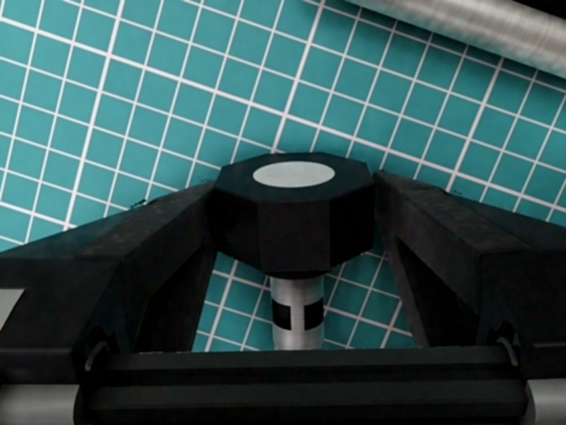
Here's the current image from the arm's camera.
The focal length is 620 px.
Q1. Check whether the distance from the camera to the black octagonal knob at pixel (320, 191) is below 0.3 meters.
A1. yes

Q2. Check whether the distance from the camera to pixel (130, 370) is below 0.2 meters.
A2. yes

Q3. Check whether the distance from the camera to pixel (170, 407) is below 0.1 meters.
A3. yes

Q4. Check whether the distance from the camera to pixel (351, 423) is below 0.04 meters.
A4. no

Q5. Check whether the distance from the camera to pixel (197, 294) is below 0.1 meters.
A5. no

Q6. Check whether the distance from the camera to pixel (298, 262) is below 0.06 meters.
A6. no

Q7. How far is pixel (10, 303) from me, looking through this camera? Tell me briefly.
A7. The estimated depth of pixel (10, 303) from the camera is 0.088 meters.

